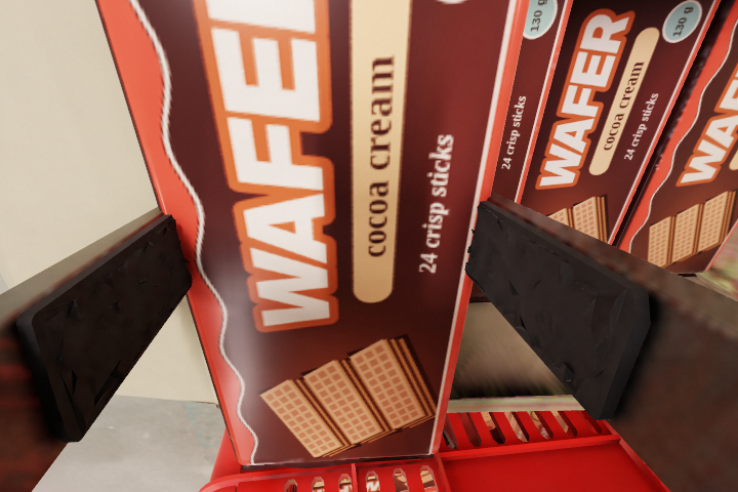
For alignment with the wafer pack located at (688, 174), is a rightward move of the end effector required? Yes
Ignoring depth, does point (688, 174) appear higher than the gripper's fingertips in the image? Yes
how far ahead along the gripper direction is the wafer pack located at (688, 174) 4.4in
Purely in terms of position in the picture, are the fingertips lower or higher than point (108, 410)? Higher
